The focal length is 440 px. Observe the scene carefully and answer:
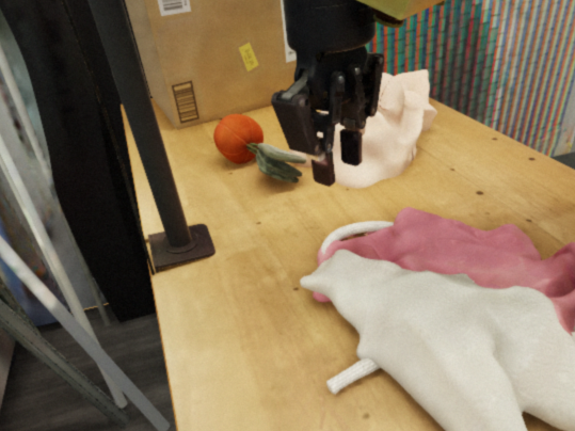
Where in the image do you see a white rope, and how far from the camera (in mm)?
(354, 371), 374 mm

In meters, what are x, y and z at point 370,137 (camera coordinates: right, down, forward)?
(0.118, -0.112, 0.627)

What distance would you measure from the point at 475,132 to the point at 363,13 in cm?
49.3

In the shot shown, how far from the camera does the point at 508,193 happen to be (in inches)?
23.33

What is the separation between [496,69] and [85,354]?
71.45 inches

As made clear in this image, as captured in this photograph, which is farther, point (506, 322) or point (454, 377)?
point (506, 322)

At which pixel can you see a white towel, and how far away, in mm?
(497, 339), 341 mm

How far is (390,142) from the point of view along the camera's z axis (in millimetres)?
633

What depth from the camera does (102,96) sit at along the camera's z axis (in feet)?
3.973

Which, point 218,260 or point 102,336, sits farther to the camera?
point 102,336

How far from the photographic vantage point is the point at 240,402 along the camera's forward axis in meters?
0.372

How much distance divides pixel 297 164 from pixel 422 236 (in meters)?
0.282

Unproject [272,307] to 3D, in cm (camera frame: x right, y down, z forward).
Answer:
(-1.6, 9.7, 45.9)

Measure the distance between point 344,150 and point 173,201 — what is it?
0.671 feet

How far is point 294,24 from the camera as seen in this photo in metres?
0.345

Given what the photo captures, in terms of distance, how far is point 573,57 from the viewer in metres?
1.700

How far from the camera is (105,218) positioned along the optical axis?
1.384 metres

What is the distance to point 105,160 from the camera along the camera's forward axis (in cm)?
128.0

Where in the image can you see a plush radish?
(238, 148)

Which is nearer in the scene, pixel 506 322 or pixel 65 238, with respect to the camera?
pixel 506 322
